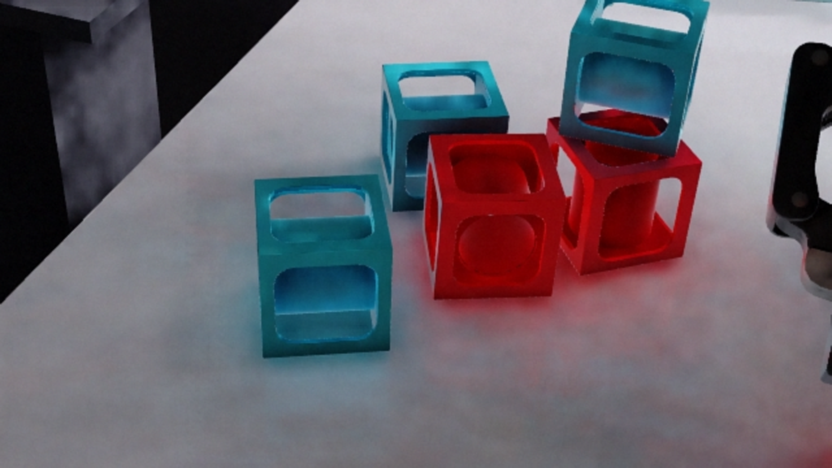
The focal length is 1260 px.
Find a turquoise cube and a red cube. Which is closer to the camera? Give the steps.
Turquoise cube: at (291, 265), depth ≈ 41.8 cm
Red cube: at (515, 230), depth ≈ 48.3 cm
Compare the depths: 41.8 < 48.3
Closer: turquoise cube
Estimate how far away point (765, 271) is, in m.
0.49
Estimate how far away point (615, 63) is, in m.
0.46
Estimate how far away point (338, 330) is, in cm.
45.3
